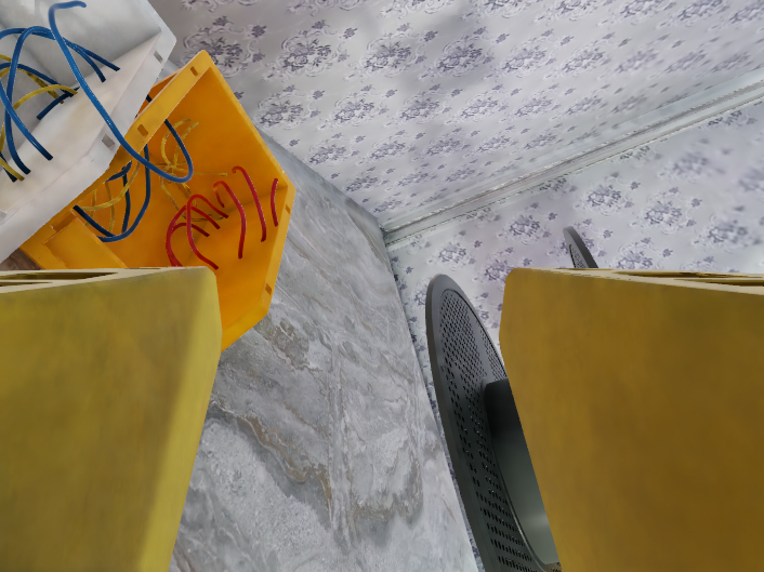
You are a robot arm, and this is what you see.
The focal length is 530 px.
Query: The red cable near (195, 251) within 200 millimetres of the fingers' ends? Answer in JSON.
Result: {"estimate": false}
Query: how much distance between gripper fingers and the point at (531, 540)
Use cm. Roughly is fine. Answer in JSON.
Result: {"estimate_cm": 19}
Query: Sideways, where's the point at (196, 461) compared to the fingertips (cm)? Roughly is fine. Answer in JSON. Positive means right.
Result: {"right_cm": -9}
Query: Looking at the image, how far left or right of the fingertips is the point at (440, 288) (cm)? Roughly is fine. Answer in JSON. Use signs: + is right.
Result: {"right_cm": 4}
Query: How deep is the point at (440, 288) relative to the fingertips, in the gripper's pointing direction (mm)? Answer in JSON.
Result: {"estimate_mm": 152}
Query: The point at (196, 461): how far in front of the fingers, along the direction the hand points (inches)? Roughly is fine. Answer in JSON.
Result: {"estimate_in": 7}
